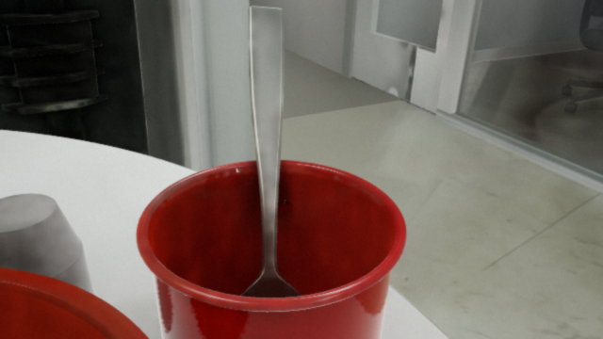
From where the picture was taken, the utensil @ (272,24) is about 204 millimetres away.
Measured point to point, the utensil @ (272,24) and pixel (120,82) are 518 millimetres apart.
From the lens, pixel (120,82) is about 661 millimetres away.
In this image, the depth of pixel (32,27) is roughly 566 millimetres.
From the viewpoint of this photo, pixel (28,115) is 619 millimetres away.
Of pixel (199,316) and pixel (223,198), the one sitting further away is pixel (223,198).
